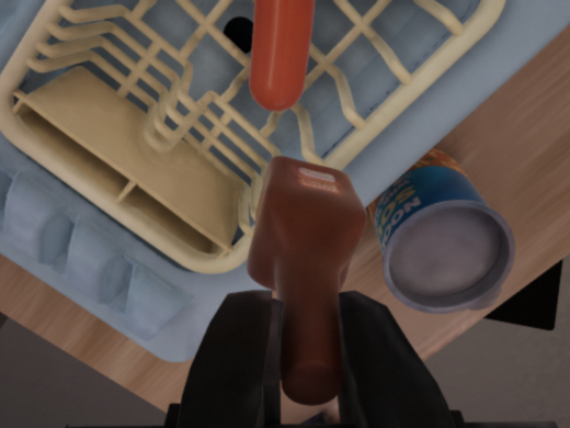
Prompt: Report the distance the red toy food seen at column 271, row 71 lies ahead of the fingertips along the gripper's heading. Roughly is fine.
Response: 14 centimetres.

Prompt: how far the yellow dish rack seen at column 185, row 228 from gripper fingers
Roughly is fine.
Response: 15 centimetres.

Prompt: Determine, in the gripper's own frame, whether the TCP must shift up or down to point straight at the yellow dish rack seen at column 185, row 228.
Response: Down.

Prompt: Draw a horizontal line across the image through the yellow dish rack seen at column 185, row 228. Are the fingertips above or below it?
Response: Below.

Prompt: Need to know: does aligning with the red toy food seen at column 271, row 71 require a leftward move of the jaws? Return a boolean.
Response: True

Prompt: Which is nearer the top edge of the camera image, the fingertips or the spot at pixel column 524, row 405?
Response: The fingertips.

